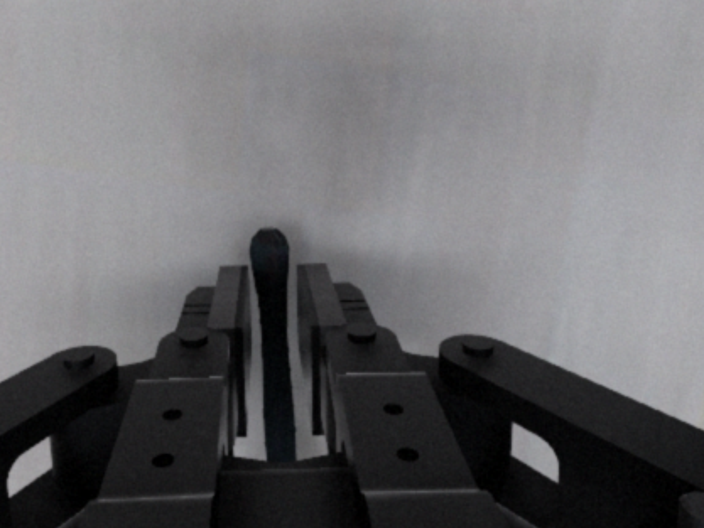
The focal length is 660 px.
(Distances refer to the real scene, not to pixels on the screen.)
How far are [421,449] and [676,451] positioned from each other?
33 mm

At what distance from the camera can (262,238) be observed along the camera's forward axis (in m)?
0.152

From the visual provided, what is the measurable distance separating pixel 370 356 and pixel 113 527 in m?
0.055

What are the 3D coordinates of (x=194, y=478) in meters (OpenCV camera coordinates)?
(-0.018, 0.022, 0.073)

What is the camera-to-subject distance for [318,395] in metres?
0.127

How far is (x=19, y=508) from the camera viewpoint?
0.102 metres

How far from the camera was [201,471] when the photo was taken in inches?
2.90

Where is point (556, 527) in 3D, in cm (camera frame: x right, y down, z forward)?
(2.6, 3.5, 10.2)

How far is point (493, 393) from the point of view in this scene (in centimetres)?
10.5

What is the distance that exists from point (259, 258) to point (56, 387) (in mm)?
63

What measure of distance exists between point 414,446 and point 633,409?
3.6 centimetres

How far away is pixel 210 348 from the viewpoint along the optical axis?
4.37 inches

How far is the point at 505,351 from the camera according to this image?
114mm

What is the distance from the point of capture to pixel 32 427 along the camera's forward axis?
3.57 inches
